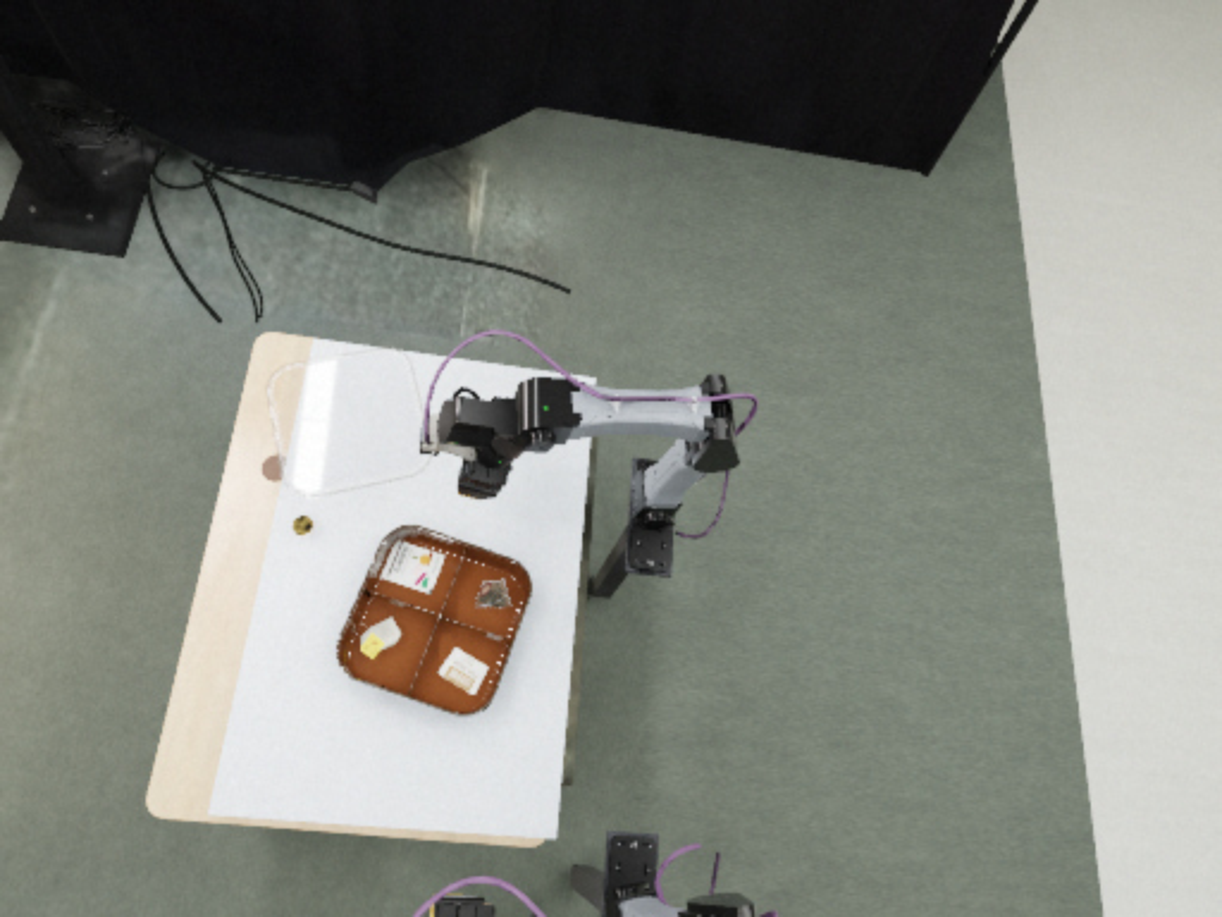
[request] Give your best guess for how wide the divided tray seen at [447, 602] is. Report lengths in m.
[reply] 0.26 meters
